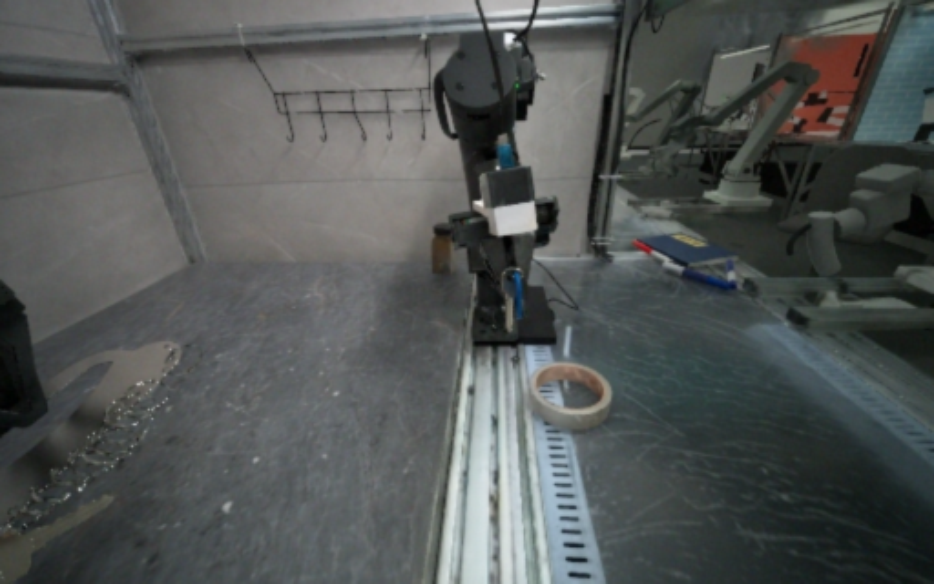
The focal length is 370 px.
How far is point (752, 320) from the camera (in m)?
0.602
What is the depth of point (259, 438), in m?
0.416
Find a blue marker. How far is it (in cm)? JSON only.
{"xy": [714, 281], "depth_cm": 70.7}
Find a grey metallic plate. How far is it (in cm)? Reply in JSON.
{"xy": [128, 382], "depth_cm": 24.7}
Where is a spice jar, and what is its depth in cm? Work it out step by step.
Position in the image: (446, 250)
Edge pixels: (443, 222), (443, 275)
Size in pixels = 275 − 222 = 53 px
Real size ≈ 11.3 cm
Depth = focal length × real size ÷ size in pixels = 370 × 11.3 ÷ 53 = 78.9 cm
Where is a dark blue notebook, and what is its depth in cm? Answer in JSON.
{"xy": [666, 245], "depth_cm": 90.0}
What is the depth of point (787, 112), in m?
1.047
